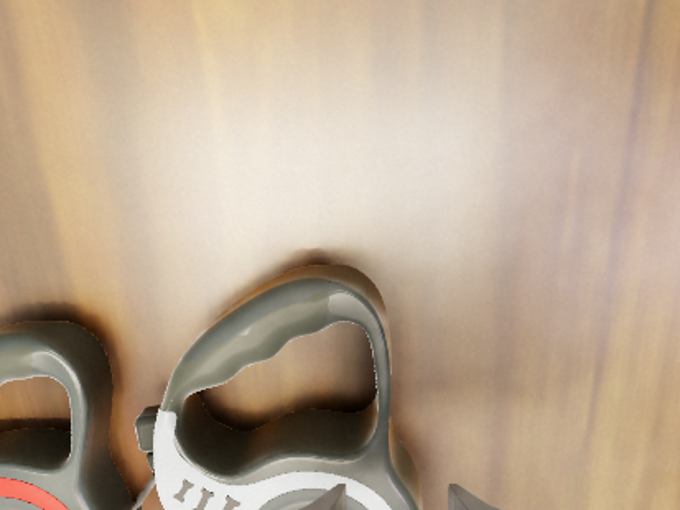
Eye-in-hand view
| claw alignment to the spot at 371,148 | 0.9 cm left, 11.3 cm up. |
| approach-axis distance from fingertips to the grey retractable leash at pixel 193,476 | 2.9 cm. |
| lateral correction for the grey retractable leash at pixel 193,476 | Left. |
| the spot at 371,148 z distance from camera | 21.4 cm. |
